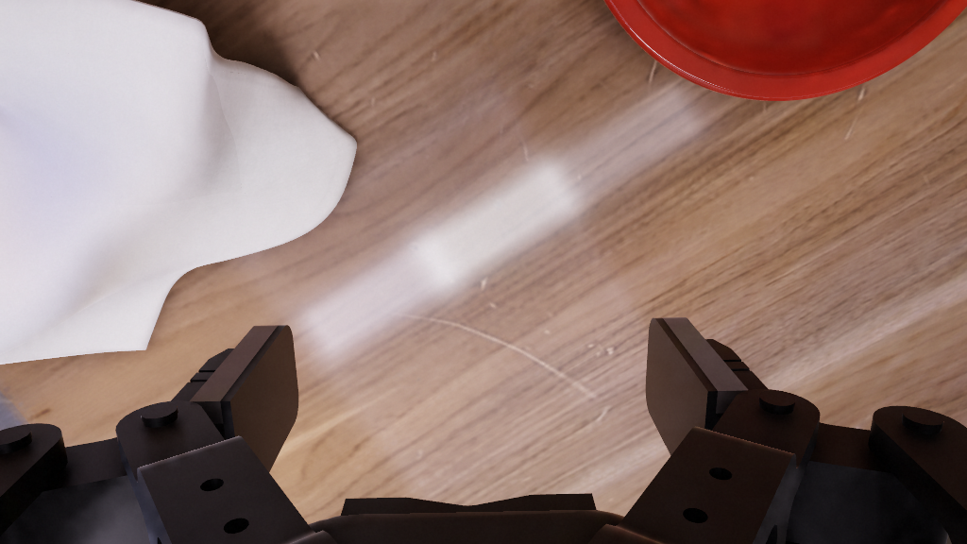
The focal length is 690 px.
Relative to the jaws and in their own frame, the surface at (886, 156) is 195 mm right, 20 mm up and 183 mm forward.
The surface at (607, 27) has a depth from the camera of 305 mm.
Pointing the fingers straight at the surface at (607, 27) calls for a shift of 60 mm right and 78 mm up.
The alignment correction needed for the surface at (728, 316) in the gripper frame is 128 mm right and 59 mm down.
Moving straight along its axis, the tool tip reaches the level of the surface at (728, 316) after 182 mm.
